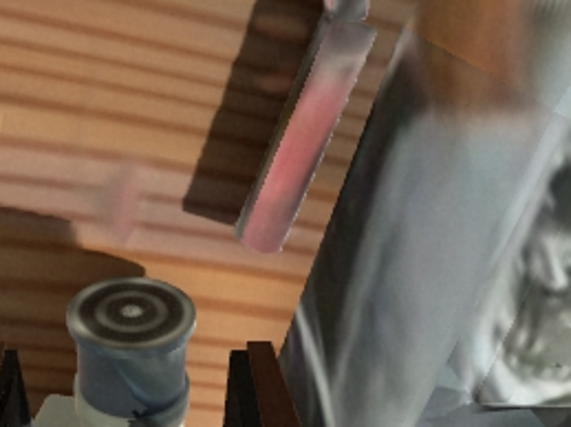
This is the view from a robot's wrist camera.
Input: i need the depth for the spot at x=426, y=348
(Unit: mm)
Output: 114
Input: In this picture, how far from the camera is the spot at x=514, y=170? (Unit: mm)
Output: 104
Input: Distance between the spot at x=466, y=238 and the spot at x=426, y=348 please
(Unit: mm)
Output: 17
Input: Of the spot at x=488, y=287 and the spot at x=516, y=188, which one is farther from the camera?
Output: spot at x=488, y=287
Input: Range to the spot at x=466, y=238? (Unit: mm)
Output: 110
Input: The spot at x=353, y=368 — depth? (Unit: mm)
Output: 133
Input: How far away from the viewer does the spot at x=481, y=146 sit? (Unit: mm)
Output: 111
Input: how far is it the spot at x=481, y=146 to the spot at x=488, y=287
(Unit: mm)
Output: 63
